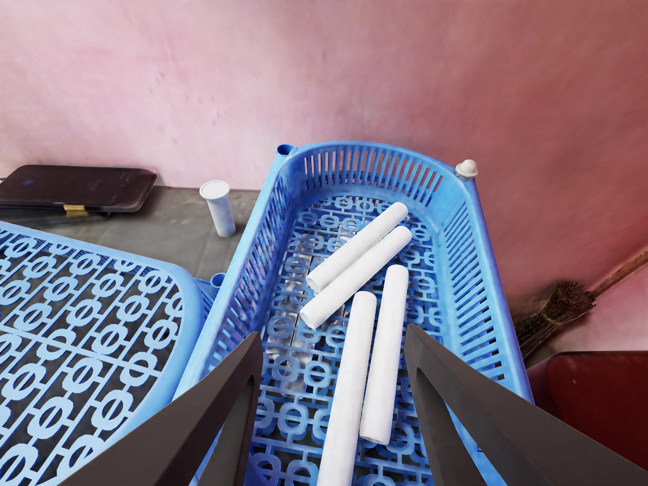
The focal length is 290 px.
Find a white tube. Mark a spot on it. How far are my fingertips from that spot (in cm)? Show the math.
Where the fingertips would meet: pixel (332, 341), depth ≈ 11.1 cm
White tube: pixel (396, 237), depth ≈ 28.8 cm
Ahead = object depth − fingertip depth = 28.8 − 11.1 = 17.7 cm
Right of the fingertips ≈ 6.9 cm
Down from the fingertips ≈ -4.3 cm
Distance = √(ahead² + right² + down²) = √(17.7² + 6.9² + (-4.3)²) = 19.5 cm
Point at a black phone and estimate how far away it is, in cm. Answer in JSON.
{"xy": [108, 187], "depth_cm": 36.4}
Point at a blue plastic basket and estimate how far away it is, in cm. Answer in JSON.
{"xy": [276, 220], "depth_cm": 28.5}
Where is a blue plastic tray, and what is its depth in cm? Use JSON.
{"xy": [201, 290], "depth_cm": 25.1}
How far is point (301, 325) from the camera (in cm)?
25.0
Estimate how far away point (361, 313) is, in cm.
23.6
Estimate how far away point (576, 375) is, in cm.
22.8
